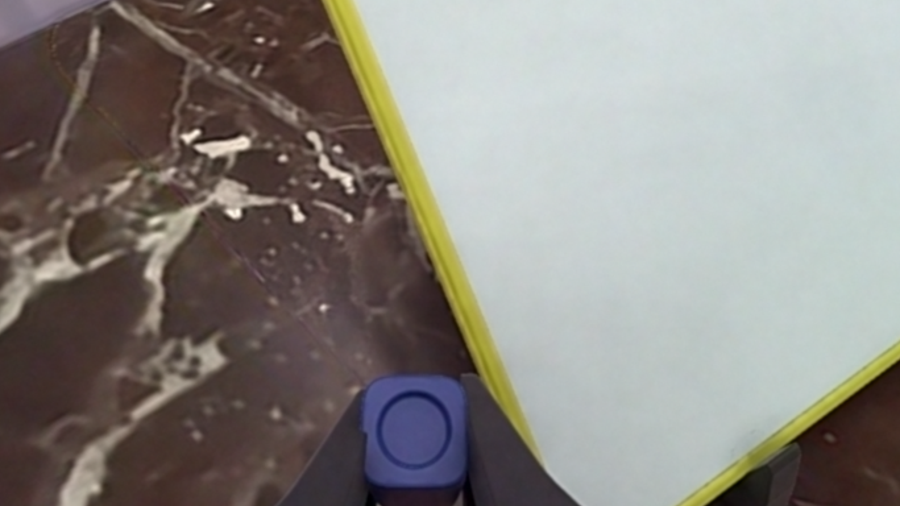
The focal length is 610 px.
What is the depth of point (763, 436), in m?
0.198
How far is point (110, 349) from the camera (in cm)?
25.0
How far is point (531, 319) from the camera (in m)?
0.169
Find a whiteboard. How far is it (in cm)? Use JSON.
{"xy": [579, 78], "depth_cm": 17.1}
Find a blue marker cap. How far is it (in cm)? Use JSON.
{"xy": [414, 415], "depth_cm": 9.2}
